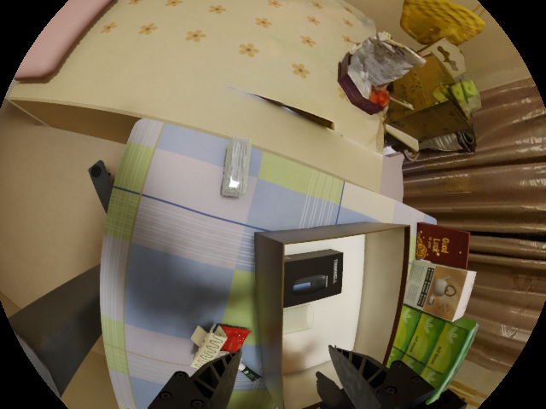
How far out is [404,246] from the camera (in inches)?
11.55

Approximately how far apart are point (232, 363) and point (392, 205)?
0.472m

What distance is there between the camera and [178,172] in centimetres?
27.9

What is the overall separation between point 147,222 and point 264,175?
0.202m

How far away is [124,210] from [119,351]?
10.89 inches

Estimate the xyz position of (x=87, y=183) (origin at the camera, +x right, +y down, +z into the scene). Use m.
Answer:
(-1.017, -0.115, 0.752)

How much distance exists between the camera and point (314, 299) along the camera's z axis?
30.3 cm

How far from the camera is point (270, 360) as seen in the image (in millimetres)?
245

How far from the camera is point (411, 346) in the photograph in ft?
1.152

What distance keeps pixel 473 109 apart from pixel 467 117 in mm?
67

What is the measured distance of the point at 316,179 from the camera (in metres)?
0.357

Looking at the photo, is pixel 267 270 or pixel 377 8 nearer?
pixel 267 270

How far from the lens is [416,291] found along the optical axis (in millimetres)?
415

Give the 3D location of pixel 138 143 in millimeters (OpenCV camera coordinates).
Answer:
(-213, -97, 256)

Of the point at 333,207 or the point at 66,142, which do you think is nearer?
the point at 333,207

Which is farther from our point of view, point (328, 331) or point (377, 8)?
point (377, 8)

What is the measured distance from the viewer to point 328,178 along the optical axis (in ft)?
1.202

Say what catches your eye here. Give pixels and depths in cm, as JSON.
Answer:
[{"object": "dark red box", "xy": [450, 254], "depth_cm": 34.8}]
